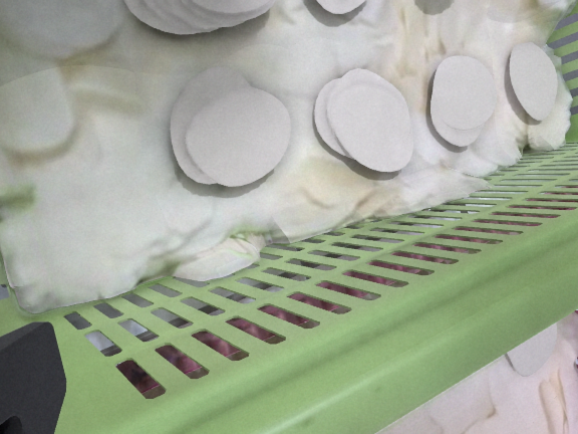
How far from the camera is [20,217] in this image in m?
0.292

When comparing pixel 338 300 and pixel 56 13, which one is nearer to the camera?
pixel 338 300

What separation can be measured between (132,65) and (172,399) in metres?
0.187

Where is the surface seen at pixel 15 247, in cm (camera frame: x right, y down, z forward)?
(-13.6, 1.5, 28.8)

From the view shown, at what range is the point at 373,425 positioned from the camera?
0.173m

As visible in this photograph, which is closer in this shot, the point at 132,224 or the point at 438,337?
the point at 438,337

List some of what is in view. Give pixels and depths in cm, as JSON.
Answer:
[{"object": "green plastic basket", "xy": [348, 374], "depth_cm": 17.5}, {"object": "overlapping white discs", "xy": [348, 110], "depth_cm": 35.3}, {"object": "single white slice", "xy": [528, 77], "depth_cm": 45.0}]

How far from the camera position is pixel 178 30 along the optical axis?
0.977 feet

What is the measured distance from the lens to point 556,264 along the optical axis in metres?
0.226

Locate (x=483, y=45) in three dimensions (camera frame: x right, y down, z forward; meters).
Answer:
(0.148, -0.130, 0.430)

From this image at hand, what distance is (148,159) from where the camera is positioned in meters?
0.307

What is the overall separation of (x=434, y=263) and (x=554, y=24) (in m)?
0.321

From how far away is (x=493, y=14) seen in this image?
42.8 cm

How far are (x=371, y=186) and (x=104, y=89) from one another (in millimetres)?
171

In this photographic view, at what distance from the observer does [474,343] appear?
0.196 metres

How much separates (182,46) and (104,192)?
88mm

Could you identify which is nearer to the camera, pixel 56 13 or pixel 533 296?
pixel 533 296

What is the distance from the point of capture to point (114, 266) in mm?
302
